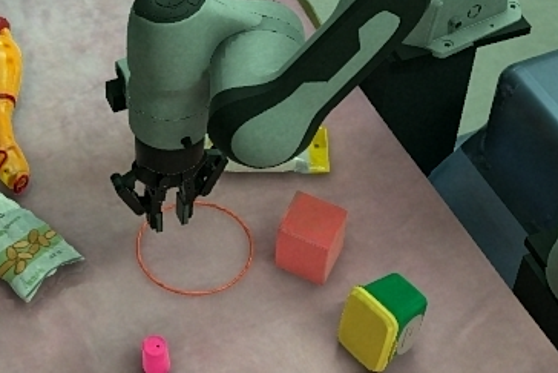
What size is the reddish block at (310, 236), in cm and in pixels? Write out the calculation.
Physical span ≈ 9.5 cm
Endpoints: (294, 273), (326, 201)
Apparent span = √((326 − 294)² + (273 − 201)²) = 79 px
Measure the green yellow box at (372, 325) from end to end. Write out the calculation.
Physical span ≈ 10.8 cm
Endpoints: (348, 351), (413, 285)
Apparent span = √((413 − 348)² + (351 − 285)²) = 93 px
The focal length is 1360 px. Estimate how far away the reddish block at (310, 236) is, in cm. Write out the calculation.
Distance = focal length × physical span / apparent span = 1360 × 9.5 / 79 = 163.5 cm
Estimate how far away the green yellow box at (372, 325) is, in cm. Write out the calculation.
Distance = focal length × physical span / apparent span = 1360 × 10.8 / 93 = 157.9 cm
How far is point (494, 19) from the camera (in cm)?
193.6
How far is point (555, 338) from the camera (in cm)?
163.5
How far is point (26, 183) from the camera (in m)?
1.743
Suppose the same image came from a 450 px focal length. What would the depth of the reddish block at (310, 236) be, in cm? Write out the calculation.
Distance = focal length × physical span / apparent span = 450 × 9.5 / 79 = 54.1 cm
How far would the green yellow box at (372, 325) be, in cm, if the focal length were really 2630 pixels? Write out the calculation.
Distance = focal length × physical span / apparent span = 2630 × 10.8 / 93 = 305.4 cm
